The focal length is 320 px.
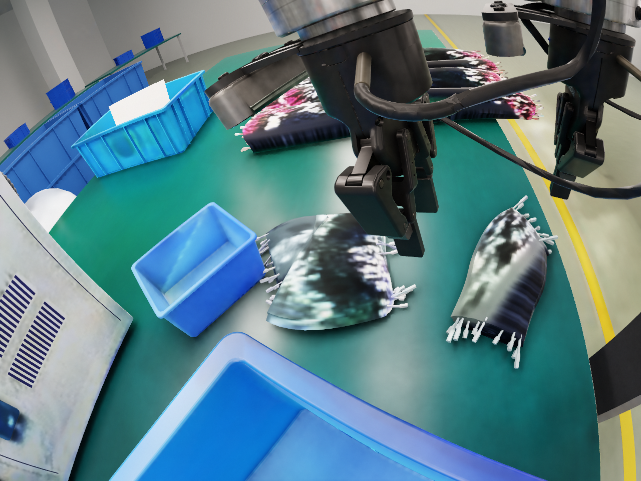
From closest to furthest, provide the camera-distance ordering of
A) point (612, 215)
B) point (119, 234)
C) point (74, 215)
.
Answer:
point (119, 234)
point (74, 215)
point (612, 215)

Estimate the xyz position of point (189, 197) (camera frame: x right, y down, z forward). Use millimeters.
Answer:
(-265, -87, 594)

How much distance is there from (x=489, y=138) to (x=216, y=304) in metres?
0.573

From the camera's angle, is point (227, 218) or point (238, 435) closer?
point (238, 435)

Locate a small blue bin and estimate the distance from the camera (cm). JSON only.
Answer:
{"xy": [188, 282], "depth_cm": 42.8}

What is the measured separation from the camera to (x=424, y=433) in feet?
0.391

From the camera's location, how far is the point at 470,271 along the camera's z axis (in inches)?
13.48

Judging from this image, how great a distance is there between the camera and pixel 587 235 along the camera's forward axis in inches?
44.40

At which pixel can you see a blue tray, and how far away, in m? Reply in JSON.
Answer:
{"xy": [153, 123], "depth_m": 0.672}

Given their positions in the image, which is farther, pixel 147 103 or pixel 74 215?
pixel 147 103

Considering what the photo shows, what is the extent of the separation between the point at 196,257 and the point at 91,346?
0.202m

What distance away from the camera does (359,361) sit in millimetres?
317

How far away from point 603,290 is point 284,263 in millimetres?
1359

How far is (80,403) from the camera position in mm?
285

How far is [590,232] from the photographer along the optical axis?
1.136 meters

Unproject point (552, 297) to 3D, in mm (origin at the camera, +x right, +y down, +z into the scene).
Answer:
(283, 70, 308)

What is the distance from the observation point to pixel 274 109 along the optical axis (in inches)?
25.27

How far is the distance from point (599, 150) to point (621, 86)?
0.189 ft

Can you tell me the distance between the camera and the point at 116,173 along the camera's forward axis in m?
0.784
